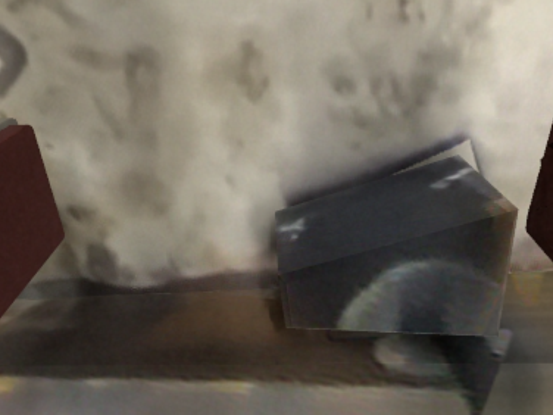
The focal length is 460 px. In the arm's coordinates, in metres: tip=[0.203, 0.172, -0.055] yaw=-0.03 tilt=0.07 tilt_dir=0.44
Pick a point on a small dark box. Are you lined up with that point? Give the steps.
Small dark box: pixel (443, 278)
Where the gripper would land: (278, 111)
Error right in the picture ≈ 0.033 m
Error up in the picture ≈ -0.028 m
Picture right, in the arm's axes = (cos(yaw), sin(yaw)) = (cos(-0.03), sin(-0.03)) = (1.000, -0.030)
Picture up, in the arm's axes = (-sin(yaw), cos(yaw)) = (0.030, 1.000)
Move = error right × picture right + error up × picture up = 0.033 × (1.000, -0.030) + (-0.028) × (0.030, 1.000) = (0.032, -0.029) m
Target = tip + move = (0.203, 0.172) + (0.032, -0.029) = (0.235, 0.143) m
Distance to move = √(0.032² + (-0.029)²) = 0.043 m
Lined up (within 0.02 m)? 0.043 ≥ 0.02, so no
